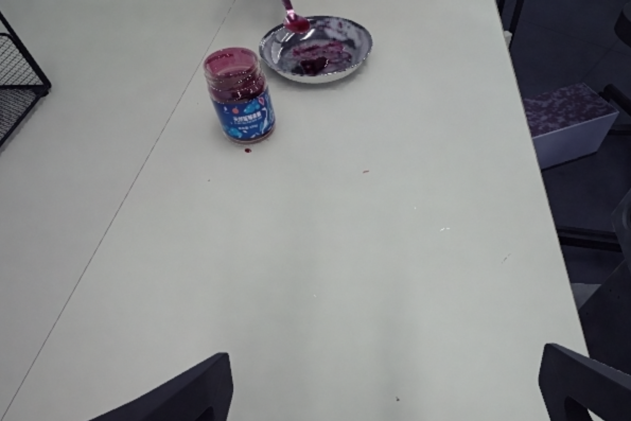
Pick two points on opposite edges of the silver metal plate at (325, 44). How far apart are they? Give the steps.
Physical span ≈ 14.2 cm
Edges: (258, 49), (372, 49)
Span in the image = 372 - 258 = 114 px
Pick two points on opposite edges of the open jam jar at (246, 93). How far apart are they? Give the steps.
Physical span ≈ 5.7 cm
Edges: (213, 105), (268, 86)
Span in the image = sqrt((268 - 213)^2 + (105 - 86)^2) = 58 px
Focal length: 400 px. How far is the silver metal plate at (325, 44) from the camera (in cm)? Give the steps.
Distance = focal length * physical span / span in the image = 400 * 14.2 / 114 = 49.8 cm
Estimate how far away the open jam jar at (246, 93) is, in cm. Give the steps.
Distance = focal length * physical span / span in the image = 400 * 5.7 / 58 = 39.3 cm
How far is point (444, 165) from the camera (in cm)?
41.0
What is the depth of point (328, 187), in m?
0.395
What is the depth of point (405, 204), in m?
0.380
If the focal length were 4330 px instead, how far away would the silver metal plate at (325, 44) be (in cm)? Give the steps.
Distance = focal length * physical span / span in the image = 4330 * 14.2 / 114 = 539.4 cm
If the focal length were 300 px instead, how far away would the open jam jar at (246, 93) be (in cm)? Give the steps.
Distance = focal length * physical span / span in the image = 300 * 5.7 / 58 = 29.5 cm
